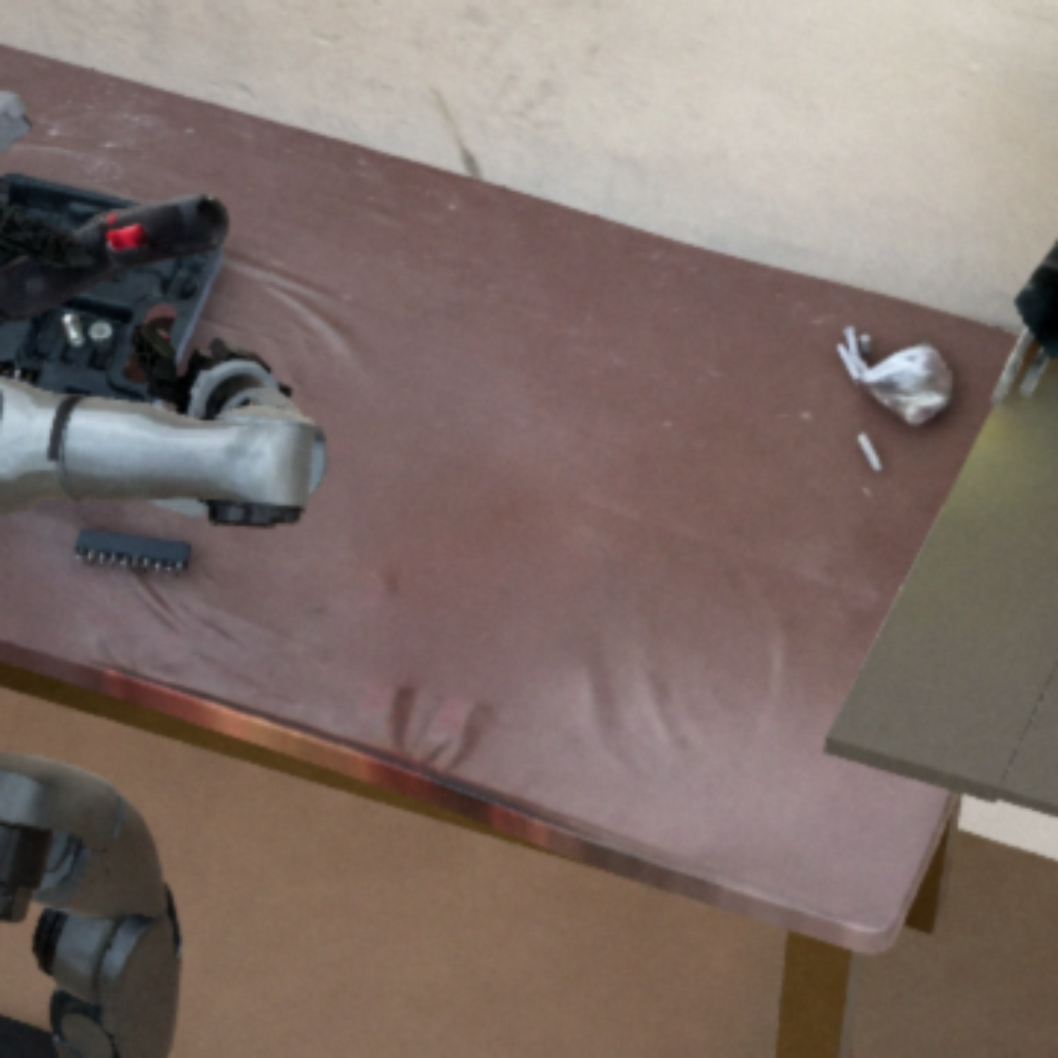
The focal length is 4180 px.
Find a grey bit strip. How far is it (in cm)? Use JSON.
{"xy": [168, 551], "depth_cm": 297.7}
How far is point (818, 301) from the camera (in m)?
3.12
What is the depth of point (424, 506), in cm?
301.7
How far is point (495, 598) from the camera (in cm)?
297.1
